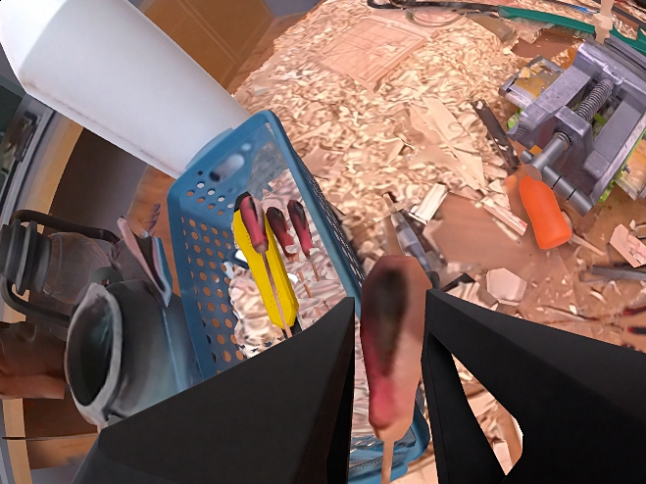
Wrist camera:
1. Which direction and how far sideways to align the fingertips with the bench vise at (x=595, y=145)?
Right: 15.9 cm.
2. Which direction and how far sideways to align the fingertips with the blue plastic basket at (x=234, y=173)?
Left: 12.8 cm.
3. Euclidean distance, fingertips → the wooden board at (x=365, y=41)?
41.8 cm.
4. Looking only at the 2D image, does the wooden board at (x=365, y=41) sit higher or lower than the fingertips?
Higher.
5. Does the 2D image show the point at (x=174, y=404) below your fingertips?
Yes.
